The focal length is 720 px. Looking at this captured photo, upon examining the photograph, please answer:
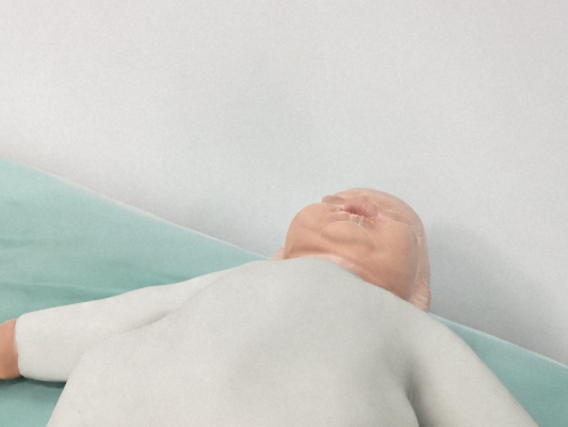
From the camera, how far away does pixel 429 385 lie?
36.1cm

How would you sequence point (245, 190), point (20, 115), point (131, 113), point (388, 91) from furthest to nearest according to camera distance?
1. point (20, 115)
2. point (131, 113)
3. point (245, 190)
4. point (388, 91)

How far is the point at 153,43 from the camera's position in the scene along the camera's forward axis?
30.00 inches

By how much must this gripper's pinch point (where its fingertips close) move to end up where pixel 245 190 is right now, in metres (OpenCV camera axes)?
(-0.032, -0.024, 0.641)

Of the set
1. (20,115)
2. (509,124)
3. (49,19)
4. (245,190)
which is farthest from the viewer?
(20,115)

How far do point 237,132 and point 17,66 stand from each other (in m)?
0.399

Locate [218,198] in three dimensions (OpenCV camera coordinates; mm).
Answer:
(-68, -16, 758)

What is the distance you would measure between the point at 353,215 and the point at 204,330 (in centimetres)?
15.9

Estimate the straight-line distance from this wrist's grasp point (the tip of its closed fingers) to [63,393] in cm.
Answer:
26.2

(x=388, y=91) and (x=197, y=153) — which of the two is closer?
(x=388, y=91)

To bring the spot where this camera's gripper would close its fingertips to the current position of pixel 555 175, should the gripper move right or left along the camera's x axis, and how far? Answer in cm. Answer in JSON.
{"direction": "right", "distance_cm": 20.1}

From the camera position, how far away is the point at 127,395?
0.988 feet

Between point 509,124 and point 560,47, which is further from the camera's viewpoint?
point 509,124

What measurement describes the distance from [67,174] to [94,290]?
39.9cm

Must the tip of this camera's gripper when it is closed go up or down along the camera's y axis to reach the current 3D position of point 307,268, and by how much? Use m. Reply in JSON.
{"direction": "down", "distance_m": 0.028}

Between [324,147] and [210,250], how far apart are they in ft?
0.458

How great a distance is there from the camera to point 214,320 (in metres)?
0.323

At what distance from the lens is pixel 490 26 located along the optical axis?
523 millimetres

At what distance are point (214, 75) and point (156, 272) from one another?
0.219 m

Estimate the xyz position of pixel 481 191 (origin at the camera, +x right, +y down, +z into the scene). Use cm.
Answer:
(15.2, -1.7, 56.1)

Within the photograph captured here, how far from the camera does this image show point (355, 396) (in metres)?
0.306

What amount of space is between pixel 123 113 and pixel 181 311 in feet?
1.683

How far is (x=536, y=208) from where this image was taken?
1.757ft

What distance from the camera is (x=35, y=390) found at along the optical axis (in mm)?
450

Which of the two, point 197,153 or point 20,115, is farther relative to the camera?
point 20,115

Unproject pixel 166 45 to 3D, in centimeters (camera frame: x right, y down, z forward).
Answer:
(-12.2, -17.4, 75.0)

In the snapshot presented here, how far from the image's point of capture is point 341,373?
31.7 centimetres
